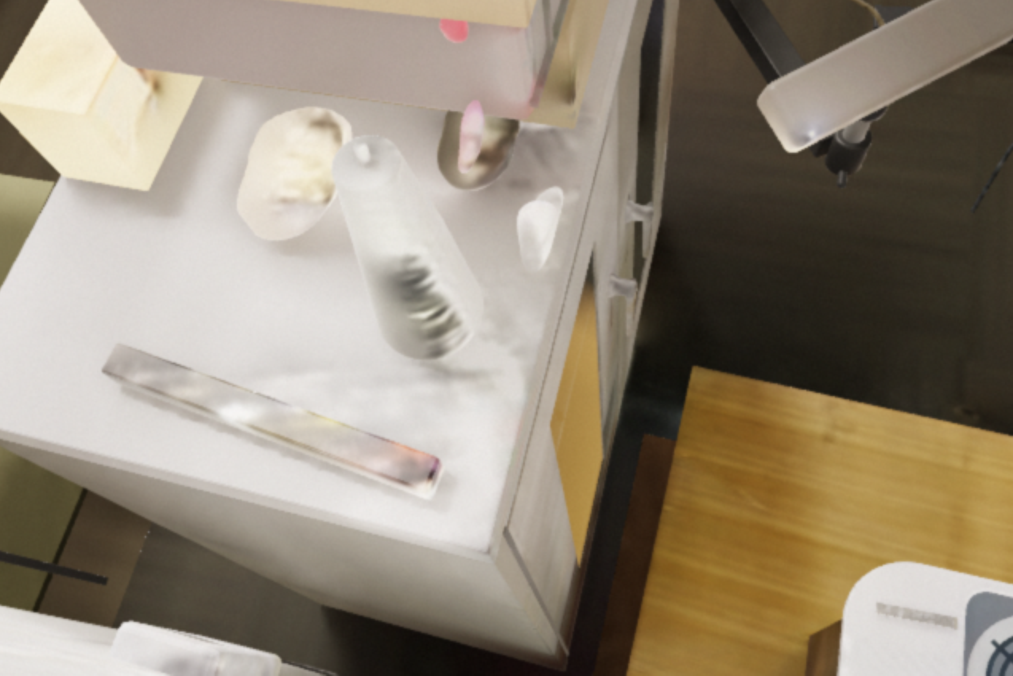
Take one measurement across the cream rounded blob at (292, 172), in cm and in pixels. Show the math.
True span: about 11.0 cm
Endpoints: (275, 240), (310, 106)
Apparent span = sqrt((310 - 275)^2 + (240 - 106)^2) = 138 px
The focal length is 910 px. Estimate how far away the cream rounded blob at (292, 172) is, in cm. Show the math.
Depth = focal length * true span / apparent span = 910 * 11.0 / 138 = 72.5 cm
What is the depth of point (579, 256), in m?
0.799
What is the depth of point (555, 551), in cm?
104.7
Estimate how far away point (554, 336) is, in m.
0.737
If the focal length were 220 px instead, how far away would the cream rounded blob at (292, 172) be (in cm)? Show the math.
Depth = focal length * true span / apparent span = 220 * 11.0 / 138 = 17.5 cm
